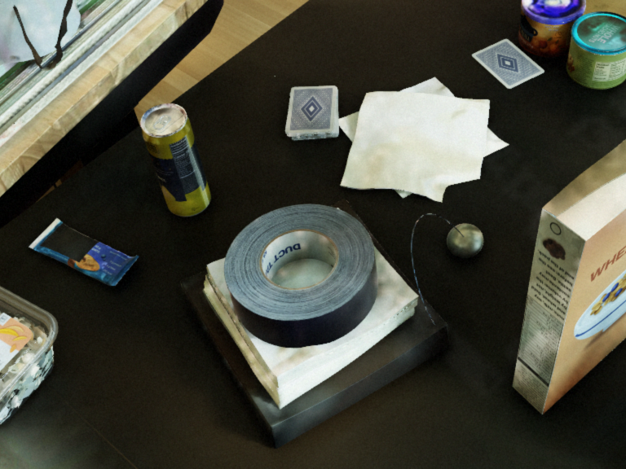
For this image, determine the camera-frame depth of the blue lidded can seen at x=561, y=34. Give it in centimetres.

118.0 cm

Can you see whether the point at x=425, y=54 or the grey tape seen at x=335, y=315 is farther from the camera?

the point at x=425, y=54

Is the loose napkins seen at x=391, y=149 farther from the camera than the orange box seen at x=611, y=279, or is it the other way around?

the loose napkins

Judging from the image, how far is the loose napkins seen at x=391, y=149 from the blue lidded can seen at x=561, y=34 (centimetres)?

29.9 cm

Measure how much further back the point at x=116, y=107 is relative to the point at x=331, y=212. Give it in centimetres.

34.1 cm

